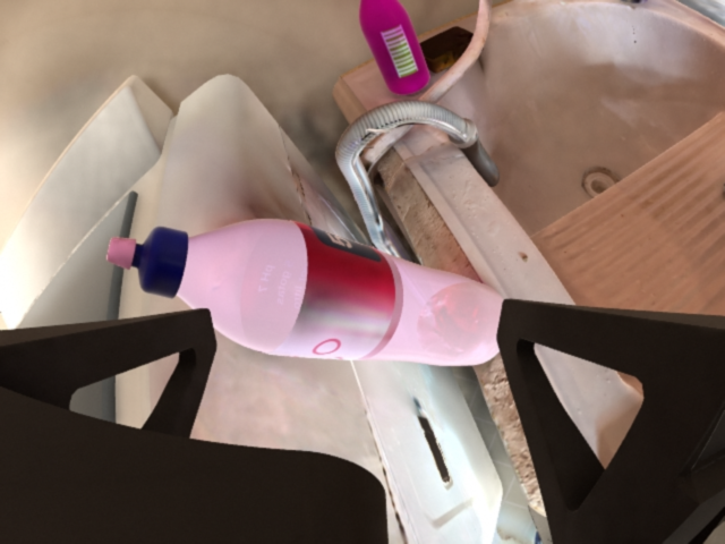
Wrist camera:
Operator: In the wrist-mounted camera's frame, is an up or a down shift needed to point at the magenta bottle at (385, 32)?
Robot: Up.
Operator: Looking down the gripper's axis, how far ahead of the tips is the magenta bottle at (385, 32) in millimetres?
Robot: 342 mm.
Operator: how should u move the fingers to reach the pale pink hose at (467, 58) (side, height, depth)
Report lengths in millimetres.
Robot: Right by 130 mm / up by 167 mm / forward by 341 mm.
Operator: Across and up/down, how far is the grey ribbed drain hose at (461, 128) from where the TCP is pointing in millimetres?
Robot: Right by 104 mm / up by 72 mm.
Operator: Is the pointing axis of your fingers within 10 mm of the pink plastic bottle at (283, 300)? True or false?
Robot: False.
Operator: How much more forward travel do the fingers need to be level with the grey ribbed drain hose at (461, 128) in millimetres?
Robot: 271 mm.
